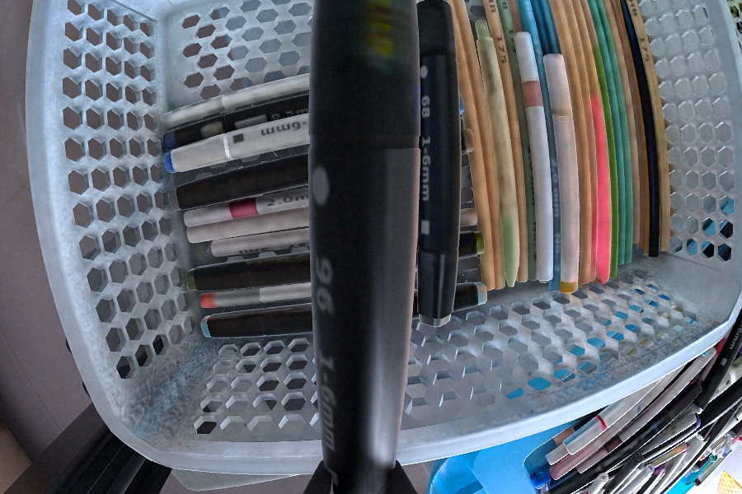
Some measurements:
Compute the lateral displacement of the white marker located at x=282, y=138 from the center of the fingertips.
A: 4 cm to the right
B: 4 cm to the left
B
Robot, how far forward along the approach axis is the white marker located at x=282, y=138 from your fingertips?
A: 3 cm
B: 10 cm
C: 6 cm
B
